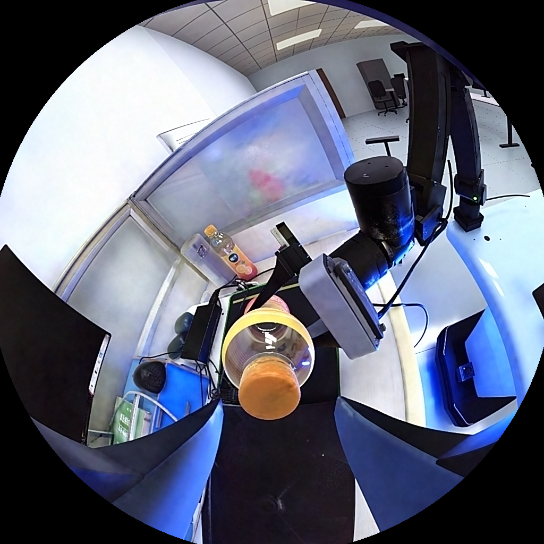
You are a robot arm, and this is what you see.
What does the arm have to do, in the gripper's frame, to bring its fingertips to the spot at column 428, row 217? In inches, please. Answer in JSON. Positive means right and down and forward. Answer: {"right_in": 6.7, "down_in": -4.9, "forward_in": 3.2}
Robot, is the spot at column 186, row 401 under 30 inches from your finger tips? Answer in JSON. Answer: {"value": true}
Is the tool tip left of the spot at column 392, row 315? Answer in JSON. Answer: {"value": true}
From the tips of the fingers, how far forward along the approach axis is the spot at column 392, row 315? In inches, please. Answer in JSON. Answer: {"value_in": 10.1}
